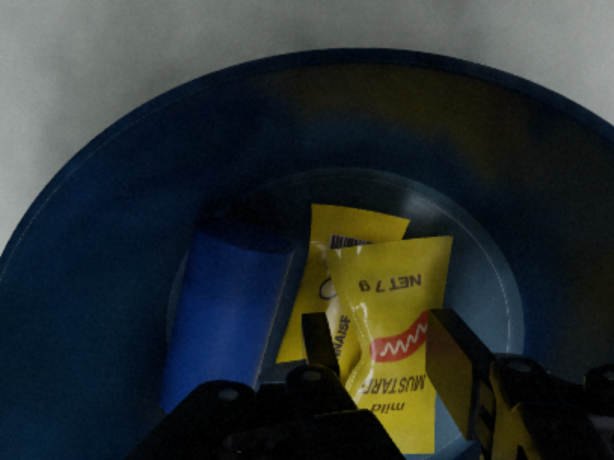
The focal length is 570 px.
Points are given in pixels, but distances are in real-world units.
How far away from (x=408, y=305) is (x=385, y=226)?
0.026 meters

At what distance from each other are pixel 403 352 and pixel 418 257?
0.031 m

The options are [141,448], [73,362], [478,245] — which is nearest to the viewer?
[141,448]

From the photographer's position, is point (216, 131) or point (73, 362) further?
point (73, 362)

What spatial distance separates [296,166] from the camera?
0.168 meters

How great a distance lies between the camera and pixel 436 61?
108 mm

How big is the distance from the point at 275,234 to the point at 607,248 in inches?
3.47

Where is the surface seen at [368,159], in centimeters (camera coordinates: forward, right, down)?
(16.4, 1.7, -1.9)

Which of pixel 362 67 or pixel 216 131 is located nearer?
pixel 362 67

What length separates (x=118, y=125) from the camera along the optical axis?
0.113 metres

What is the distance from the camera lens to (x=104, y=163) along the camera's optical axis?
119 millimetres

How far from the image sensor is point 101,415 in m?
0.165

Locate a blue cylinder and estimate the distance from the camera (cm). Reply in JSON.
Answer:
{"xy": [243, 276], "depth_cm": 15.5}

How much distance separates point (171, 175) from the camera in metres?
0.141

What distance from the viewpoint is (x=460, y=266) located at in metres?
0.181

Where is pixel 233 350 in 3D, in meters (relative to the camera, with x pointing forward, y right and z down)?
(0.162, -0.022, 0.035)

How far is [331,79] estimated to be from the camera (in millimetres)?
115

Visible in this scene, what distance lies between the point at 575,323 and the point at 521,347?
0.026 m
